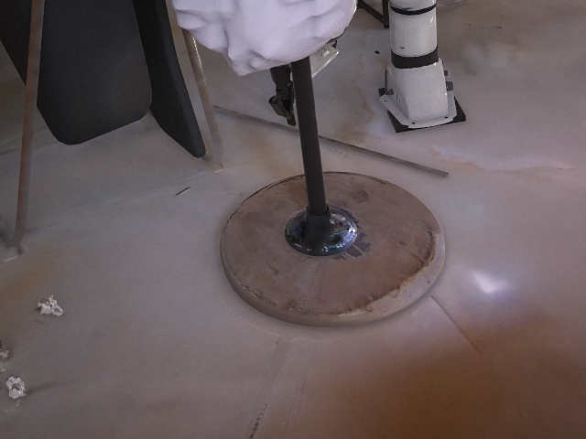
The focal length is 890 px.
| the long metal rod @ (359, 148) z distance from camera | 6.8 feet |
| depth of the chair @ (70, 85) | 5.9 feet |
| nearest pick (the spot at pixel (215, 145), the spot at pixel (253, 302)) | the spot at pixel (253, 302) |
| depth at the spot at pixel (345, 266) | 5.6 feet |
| depth order the spot at pixel (388, 243) vs the spot at pixel (265, 63) - farther | the spot at pixel (388, 243) |
